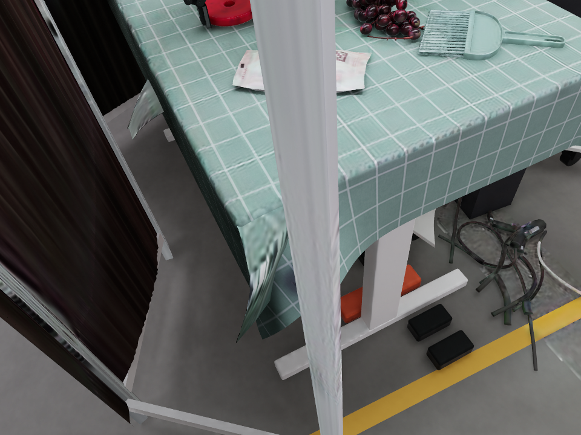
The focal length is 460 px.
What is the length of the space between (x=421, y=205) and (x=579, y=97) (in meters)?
0.254

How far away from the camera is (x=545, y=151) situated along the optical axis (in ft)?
2.199

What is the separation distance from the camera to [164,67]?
68.5 centimetres

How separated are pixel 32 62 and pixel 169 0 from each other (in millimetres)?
254

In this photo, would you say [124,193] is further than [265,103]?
Yes

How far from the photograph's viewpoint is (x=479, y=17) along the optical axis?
68.7 centimetres

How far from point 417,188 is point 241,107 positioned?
25.2 centimetres

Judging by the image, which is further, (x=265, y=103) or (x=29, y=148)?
(x=29, y=148)

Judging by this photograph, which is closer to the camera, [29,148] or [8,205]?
[8,205]

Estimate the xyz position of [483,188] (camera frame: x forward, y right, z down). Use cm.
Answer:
(124.3, 52.3, -8.0)

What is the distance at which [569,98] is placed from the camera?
601 mm

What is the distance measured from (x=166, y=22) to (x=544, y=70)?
578 mm

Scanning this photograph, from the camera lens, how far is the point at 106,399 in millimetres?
870

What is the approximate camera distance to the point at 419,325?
3.658ft

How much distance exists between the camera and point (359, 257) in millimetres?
1275

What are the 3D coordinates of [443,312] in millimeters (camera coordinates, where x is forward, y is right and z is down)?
(1130, 376, 234)

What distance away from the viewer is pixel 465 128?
55.0 centimetres
